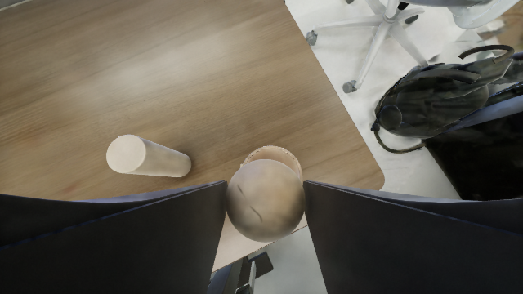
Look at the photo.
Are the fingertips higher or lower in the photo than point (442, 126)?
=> In the photo, the fingertips appear lower than point (442, 126).
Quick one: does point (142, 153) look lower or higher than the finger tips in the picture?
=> In the picture, point (142, 153) appears higher than the finger tips.
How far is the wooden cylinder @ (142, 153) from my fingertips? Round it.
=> 10 centimeters, roughly.
